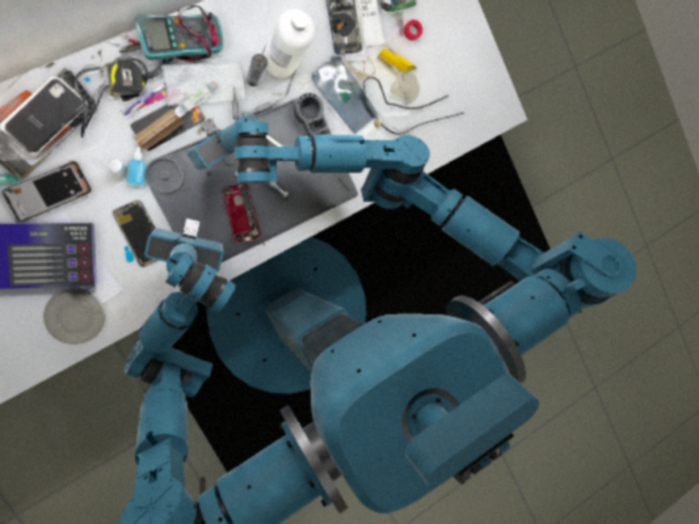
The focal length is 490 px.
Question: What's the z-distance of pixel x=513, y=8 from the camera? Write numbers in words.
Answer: Two hundred twenty-five centimetres.

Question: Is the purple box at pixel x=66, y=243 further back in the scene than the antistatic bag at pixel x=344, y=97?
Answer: No.

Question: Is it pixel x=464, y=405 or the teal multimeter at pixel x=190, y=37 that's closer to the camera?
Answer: Pixel x=464, y=405.

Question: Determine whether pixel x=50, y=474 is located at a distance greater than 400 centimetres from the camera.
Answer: No.

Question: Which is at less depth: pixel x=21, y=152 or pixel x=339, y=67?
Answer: Pixel x=21, y=152.

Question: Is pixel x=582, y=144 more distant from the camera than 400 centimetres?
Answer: No.

